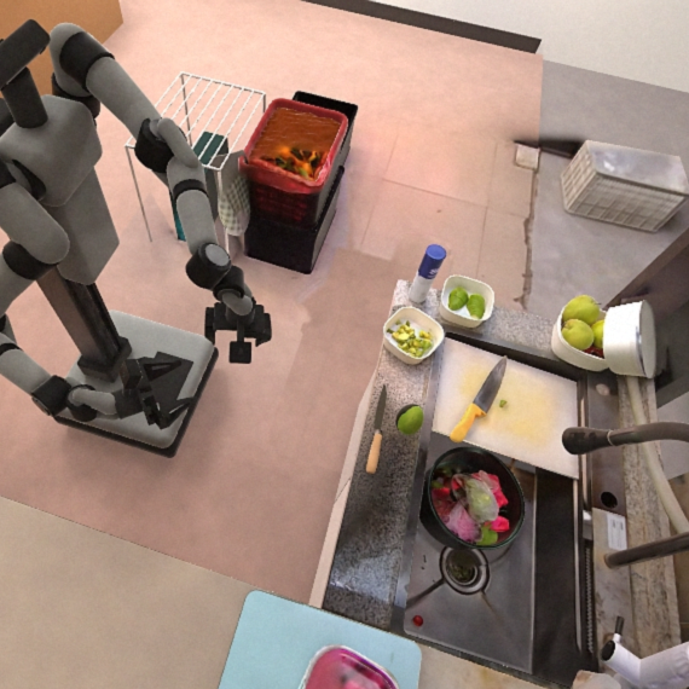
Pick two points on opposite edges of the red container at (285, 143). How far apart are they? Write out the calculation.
Physical span ≈ 36.7 cm
Edges: (252, 134), (334, 158)
Apparent span = sqrt((334 - 252)^2 + (158 - 134)^2) = 85 px
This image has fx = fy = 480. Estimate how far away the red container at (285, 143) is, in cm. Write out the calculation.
Depth = focal length * physical span / apparent span = 480 * 36.7 / 85 = 207.2 cm
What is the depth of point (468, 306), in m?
1.289
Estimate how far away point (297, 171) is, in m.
1.996
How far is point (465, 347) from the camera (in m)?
1.254
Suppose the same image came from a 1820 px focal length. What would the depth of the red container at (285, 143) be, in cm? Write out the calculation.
Depth = focal length * physical span / apparent span = 1820 * 36.7 / 85 = 785.8 cm
